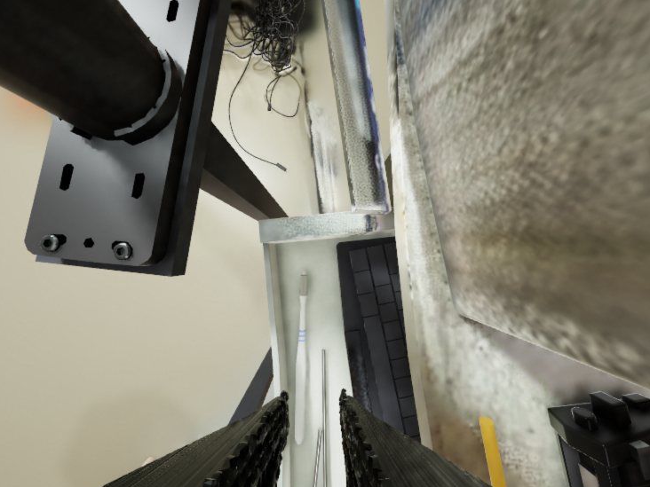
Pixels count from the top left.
which of the spot at pixel (x=483, y=186) and the spot at pixel (x=327, y=219) does the camera see from farther away
[a] the spot at pixel (x=483, y=186)
[b] the spot at pixel (x=327, y=219)

b

How far from the yellow screwdriver located at (x=495, y=463) is the spot at pixel (x=625, y=446)?
[a] 0.113 m
[b] 0.058 m

b

Quick one: the spot at pixel (x=472, y=124) or the spot at pixel (x=114, y=195), which is farther out from the camera?
[a] the spot at pixel (x=114, y=195)
[b] the spot at pixel (x=472, y=124)

a

Distance from camera to the yellow screwdriver located at (x=495, y=463): does it exceed 0.04 m?
[a] Yes
[b] No

a

